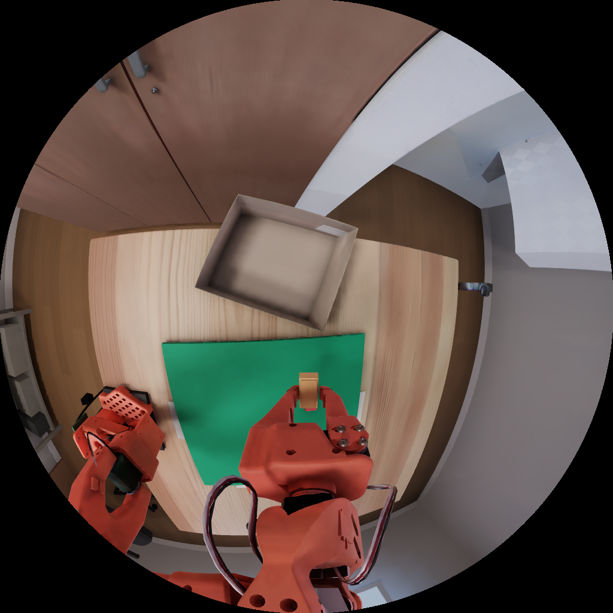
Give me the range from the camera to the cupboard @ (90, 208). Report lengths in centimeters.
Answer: 38.1 cm or so.
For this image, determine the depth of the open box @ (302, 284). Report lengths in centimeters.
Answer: I'd estimate 24.6 cm.
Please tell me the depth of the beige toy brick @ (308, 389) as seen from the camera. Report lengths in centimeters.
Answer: Close to 16.5 cm.
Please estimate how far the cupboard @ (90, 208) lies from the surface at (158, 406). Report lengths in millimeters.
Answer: The distance is about 707 mm.
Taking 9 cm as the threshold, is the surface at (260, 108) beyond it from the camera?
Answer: yes
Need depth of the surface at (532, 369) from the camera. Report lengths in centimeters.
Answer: It's about 91.0 cm away.
